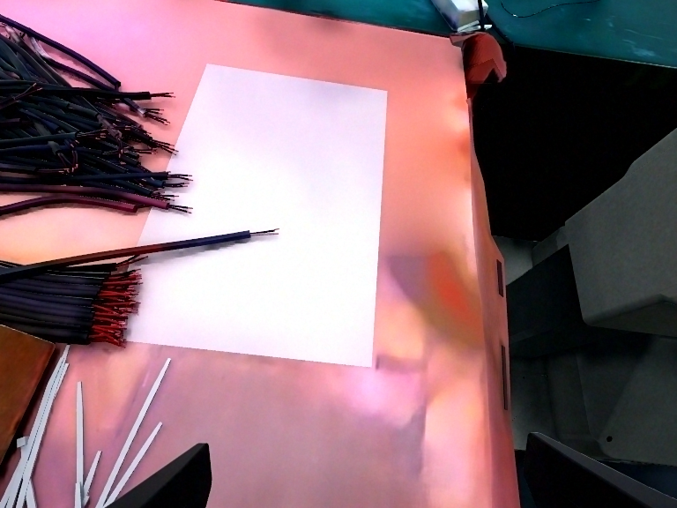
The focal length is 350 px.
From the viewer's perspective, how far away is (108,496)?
21.8cm

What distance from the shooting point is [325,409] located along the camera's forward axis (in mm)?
252

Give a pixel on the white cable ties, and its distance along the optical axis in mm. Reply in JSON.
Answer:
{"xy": [23, 472], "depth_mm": 216}

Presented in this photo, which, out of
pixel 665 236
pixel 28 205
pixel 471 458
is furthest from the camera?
pixel 665 236

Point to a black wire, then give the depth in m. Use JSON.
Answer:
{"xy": [70, 71], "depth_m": 0.348}

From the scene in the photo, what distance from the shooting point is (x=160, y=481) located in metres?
0.076

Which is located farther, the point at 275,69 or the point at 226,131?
the point at 275,69

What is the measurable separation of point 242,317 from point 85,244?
14.3 centimetres

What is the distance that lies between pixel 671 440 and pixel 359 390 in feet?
2.364

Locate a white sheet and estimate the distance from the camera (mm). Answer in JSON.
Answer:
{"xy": [318, 200], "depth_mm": 321}

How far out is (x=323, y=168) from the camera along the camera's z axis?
33.6 cm

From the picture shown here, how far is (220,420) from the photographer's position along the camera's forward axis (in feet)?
0.793

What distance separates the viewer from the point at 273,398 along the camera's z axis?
251mm

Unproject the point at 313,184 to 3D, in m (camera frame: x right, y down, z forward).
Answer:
(-0.023, -0.065, 0.327)

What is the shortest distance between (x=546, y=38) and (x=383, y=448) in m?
0.520

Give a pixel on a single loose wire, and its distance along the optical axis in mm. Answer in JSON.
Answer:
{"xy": [49, 264], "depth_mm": 248}

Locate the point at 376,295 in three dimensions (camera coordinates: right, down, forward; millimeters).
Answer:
(32, 35, 291)

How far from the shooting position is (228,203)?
0.311 meters

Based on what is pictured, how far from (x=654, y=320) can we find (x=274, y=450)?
0.468 meters

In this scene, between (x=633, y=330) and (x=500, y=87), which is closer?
(x=633, y=330)

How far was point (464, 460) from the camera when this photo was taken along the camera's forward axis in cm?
24.9
